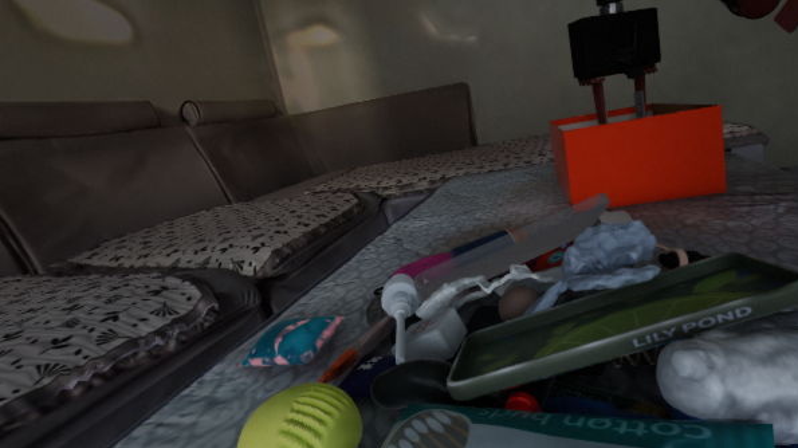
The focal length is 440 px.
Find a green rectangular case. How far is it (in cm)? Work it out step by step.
Position in the image: (545, 350)
Endpoints: (452, 367), (795, 269)
Apparent size = √((795 - 452)² + (367 - 269)²) = 357 px
True size ≈ 15.7 cm
Depth = focal length · true size / apparent size = 440 · 15.7 / 357 = 19.4 cm
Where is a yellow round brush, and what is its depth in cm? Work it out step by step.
Position in the image: (303, 432)
Endpoints: (238, 437), (360, 437)
Apparent size = 360 - 238 = 122 px
True size ≈ 5.1 cm
Depth = focal length · true size / apparent size = 440 · 5.1 / 122 = 18.4 cm
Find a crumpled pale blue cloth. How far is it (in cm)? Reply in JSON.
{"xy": [620, 248], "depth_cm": 26.6}
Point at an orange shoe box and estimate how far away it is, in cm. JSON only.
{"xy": [635, 144], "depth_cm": 54.8}
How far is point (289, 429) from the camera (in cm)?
18.2
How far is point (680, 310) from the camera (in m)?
0.197
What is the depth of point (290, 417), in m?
0.186
